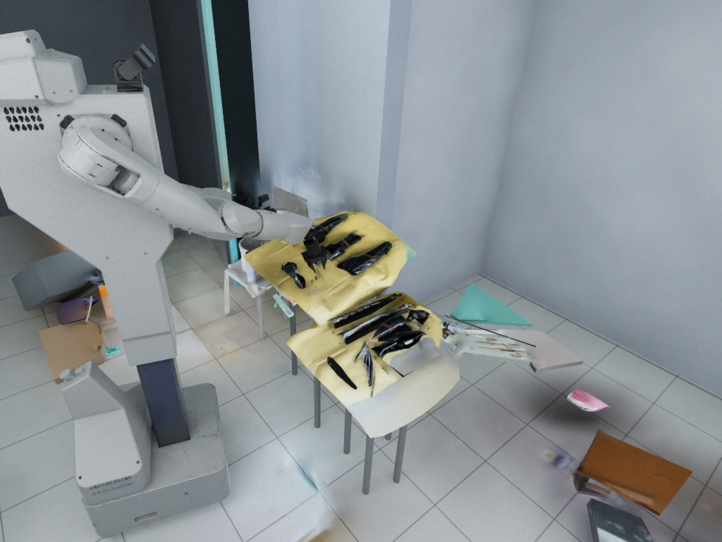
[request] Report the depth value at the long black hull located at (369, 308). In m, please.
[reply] ~1.76 m
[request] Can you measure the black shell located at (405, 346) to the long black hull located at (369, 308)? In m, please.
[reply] ~0.25 m
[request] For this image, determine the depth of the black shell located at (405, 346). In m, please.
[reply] ~1.58 m
